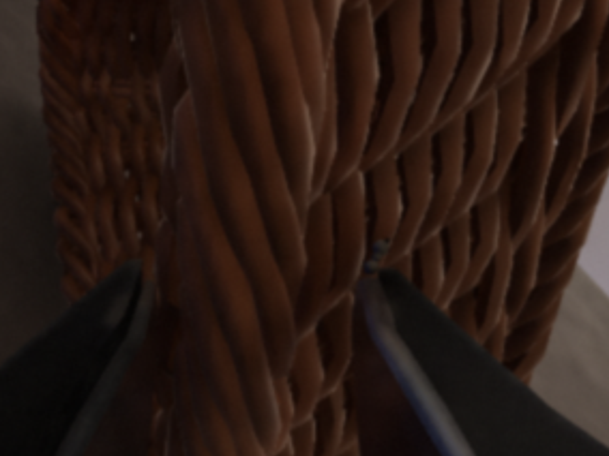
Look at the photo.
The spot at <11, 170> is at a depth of 326mm.
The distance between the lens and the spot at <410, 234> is 140mm.
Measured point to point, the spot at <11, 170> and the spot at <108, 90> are 32mm apart.
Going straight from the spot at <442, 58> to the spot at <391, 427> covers 34mm.
